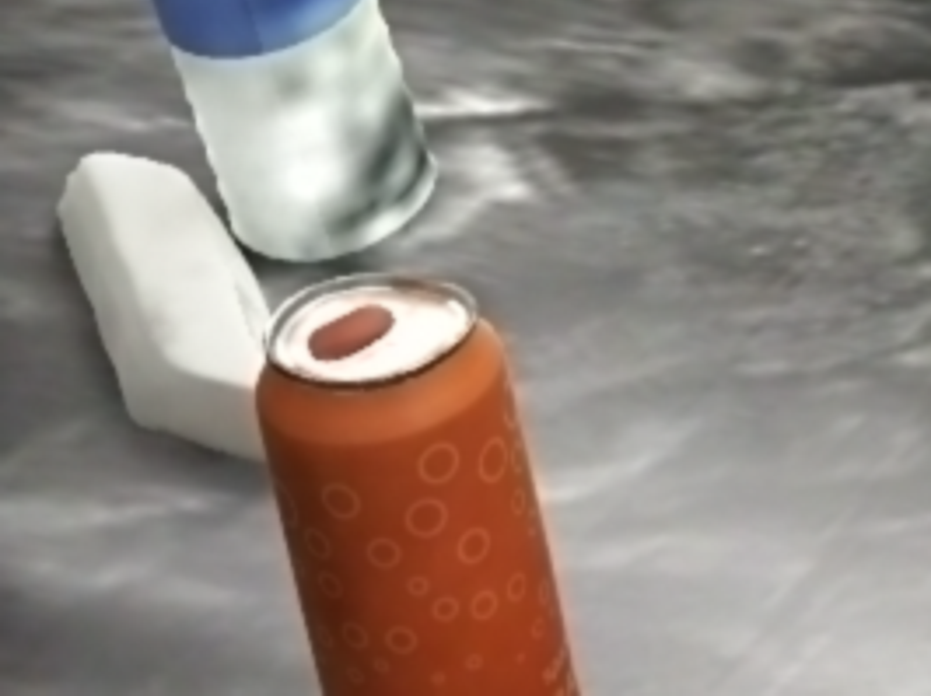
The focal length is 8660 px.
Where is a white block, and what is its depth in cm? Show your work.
Pixel: (173, 285)
Edge pixels: (101, 337), (255, 280)
Span in the image = √((255 − 101)² + (337 − 280)²) = 164 px
True span ≈ 4.8 cm
Depth = focal length × true span / span in the image = 8660 × 4.8 / 164 = 253.5 cm
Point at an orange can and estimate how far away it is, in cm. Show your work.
Pixel: (393, 421)
Edge pixels: (284, 524), (531, 469)
Span in the image = √((531 − 284)² + (524 − 469)²) = 253 px
True span ≈ 6.4 cm
Depth = focal length × true span / span in the image = 8660 × 6.4 / 253 = 219.1 cm
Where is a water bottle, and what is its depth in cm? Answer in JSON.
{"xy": [323, 148], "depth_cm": 250.9}
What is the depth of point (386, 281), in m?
2.216
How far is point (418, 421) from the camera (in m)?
2.177
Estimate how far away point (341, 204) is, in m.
2.518
